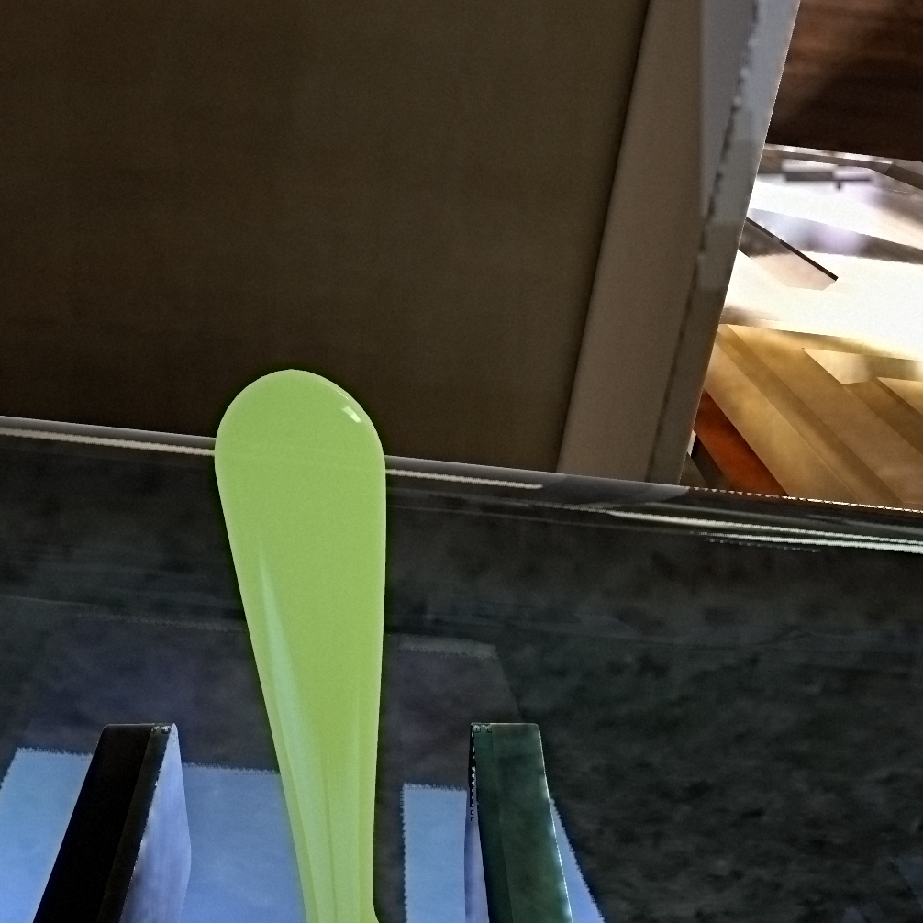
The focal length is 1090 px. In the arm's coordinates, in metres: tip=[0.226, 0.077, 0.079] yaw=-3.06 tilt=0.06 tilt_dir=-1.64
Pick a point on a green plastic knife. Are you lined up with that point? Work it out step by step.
Green plastic knife: pixel (323, 613)
Where the gripper would land: (335, 621)
Error right in the image ≈ -0.002 m
Error up in the image ≈ 0.001 m
Image right, in the arm's axes = (cos(yaw), sin(yaw)) = (cos(-3.06), sin(-3.06)) = (-0.997, -0.082)
Image up, in the arm's axes = (-sin(yaw), cos(yaw)) = (0.082, -0.997)
Move = error right * image right + error up * image up = -0.002 * (-0.997, -0.082) + 0.001 * (0.082, -0.997) = (0.002, -0.001) m
New position = tip + move = (0.226, 0.077) + (0.002, -0.001) = (0.228, 0.076) m
Length of the move = sqrt(0.002^2 + (-0.001)^2) = 0.002 m
Lined up (within 0.02 m)? 0.002 < 0.02, so yes
